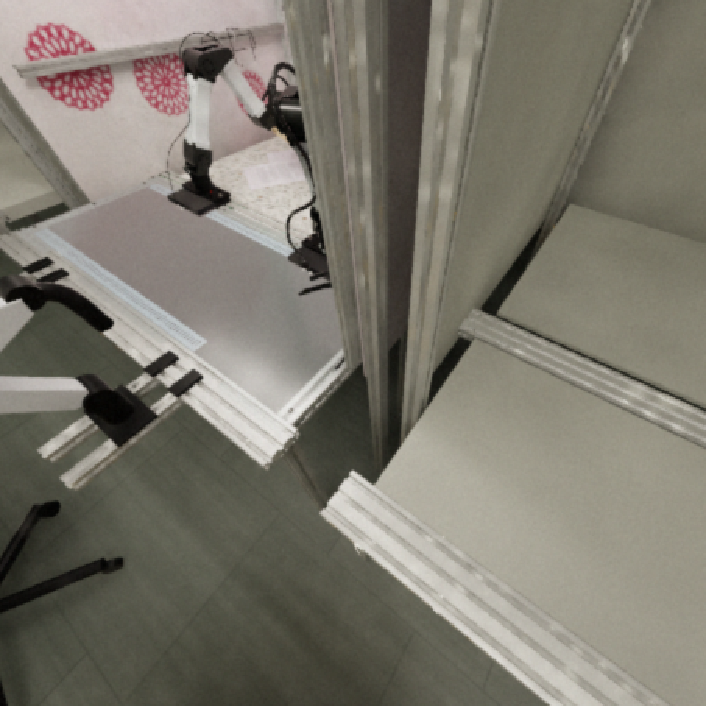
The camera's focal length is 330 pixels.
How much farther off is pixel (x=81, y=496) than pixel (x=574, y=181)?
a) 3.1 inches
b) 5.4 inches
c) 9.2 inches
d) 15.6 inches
d
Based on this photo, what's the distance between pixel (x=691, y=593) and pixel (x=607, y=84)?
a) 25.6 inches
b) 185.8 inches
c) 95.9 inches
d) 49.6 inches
d
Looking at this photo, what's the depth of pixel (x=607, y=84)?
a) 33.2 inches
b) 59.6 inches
a
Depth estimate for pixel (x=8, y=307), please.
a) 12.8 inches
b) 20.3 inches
b
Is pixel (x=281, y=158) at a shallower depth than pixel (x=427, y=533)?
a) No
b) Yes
a
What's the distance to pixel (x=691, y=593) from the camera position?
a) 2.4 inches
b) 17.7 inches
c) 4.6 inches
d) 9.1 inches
b
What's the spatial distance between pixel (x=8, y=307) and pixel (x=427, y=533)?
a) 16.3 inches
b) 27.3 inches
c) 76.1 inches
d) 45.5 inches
b
